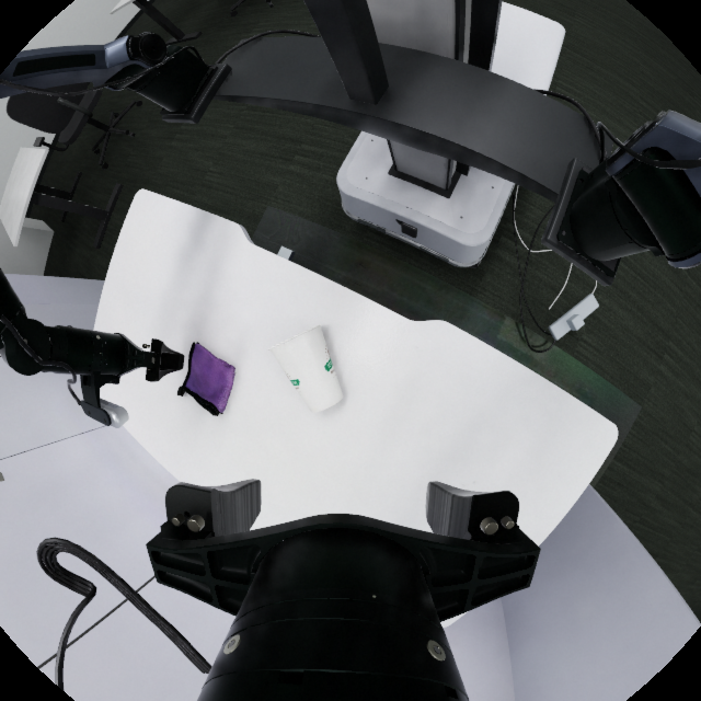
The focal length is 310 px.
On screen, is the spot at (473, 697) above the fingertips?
No.
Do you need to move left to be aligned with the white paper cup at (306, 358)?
Yes
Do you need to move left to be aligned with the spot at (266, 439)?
Yes
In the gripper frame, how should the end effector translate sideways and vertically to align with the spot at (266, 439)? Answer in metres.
Left: 0.152 m; down: 0.062 m.
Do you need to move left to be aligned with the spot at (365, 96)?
No
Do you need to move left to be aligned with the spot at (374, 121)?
No
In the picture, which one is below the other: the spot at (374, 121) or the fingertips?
The fingertips.
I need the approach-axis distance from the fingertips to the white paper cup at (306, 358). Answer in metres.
Approximately 0.254 m.
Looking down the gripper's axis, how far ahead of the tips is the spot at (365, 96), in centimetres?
Approximately 9.2 cm.
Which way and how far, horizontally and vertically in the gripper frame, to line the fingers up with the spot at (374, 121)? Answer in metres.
Right: 0.033 m; up: 0.378 m.
